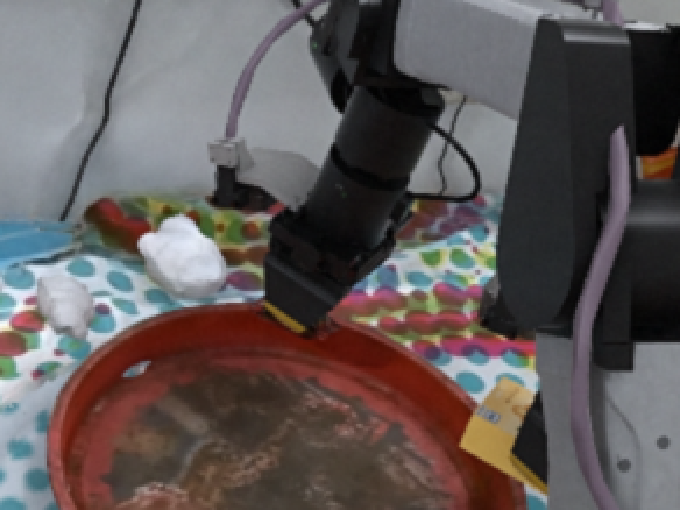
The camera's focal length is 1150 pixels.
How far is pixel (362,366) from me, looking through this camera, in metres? Around 0.931 metres.
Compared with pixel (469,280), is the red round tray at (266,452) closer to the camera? Yep.
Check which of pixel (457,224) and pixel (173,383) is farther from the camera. Pixel (457,224).
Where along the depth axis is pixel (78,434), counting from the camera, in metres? Around 0.807 metres.
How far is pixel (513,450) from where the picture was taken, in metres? Around 0.705 metres.
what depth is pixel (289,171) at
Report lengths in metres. Around 0.800 metres.
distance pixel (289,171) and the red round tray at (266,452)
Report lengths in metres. Around 0.207 metres.
